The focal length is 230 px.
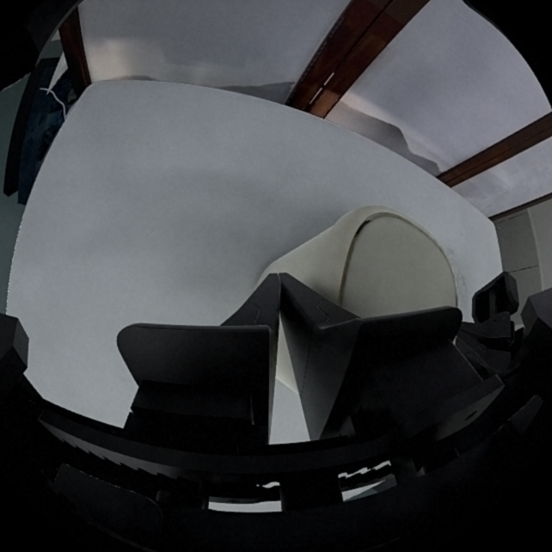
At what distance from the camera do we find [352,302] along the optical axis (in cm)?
10.1

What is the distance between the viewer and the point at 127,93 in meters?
0.192

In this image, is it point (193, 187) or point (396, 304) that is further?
point (193, 187)

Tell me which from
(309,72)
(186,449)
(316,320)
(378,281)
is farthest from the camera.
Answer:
(309,72)

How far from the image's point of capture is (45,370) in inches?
5.19

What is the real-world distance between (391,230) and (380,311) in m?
0.046

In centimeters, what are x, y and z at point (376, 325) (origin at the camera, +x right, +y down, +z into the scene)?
(1.7, 0.9, 3.7)

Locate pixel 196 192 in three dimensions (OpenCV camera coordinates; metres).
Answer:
(-0.080, -0.084, 0.214)

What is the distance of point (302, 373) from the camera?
7.4 centimetres

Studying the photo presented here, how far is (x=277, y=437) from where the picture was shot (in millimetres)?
210

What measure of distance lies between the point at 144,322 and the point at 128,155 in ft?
0.574

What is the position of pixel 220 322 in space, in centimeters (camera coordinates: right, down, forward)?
(-5.0, 4.4, 20.7)

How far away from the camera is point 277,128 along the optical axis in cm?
26.4

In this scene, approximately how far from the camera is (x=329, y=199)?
27.5 cm

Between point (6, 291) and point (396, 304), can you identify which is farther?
point (6, 291)

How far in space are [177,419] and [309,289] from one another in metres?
0.063

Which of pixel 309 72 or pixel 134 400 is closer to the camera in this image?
pixel 134 400

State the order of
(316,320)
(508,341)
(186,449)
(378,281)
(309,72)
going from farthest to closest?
(309,72), (508,341), (378,281), (316,320), (186,449)

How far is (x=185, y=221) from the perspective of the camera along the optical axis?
0.207 metres

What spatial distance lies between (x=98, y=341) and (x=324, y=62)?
19.10 inches

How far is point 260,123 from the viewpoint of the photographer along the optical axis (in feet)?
0.839

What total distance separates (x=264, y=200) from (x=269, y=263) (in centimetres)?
6.9

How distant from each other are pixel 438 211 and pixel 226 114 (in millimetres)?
436
